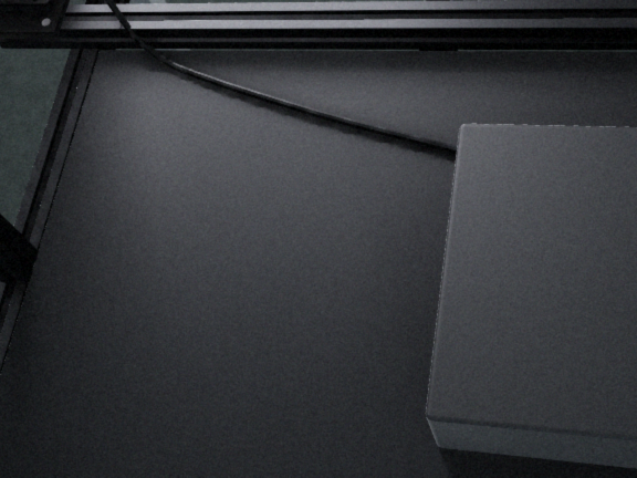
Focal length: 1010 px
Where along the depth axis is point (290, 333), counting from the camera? Approx. 78.7 centimetres
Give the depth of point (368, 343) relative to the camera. Approx. 77.0 centimetres
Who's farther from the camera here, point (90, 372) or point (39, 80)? Point (39, 80)
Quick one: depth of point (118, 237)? Approx. 86.1 centimetres
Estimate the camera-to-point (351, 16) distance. Approx. 89.2 centimetres
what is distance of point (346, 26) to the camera Approx. 88.1 centimetres
